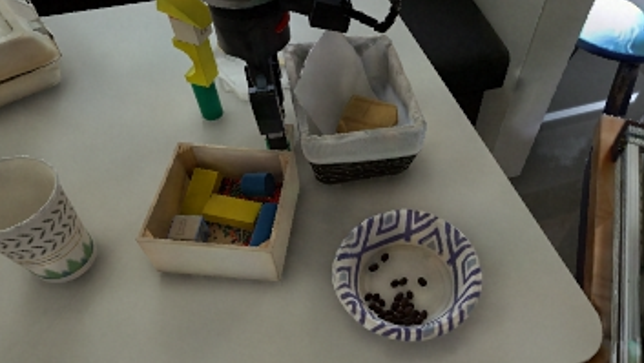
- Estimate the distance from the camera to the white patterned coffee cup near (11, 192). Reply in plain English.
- Close to 51.6 centimetres.
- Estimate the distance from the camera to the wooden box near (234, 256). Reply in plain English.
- Close to 48.6 centimetres.
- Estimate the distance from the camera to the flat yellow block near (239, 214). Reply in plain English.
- Close to 55.0 centimetres.
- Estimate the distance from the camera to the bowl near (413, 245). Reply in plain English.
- Close to 53.0 centimetres.
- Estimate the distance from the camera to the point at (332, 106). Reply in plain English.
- Close to 60.7 centimetres.
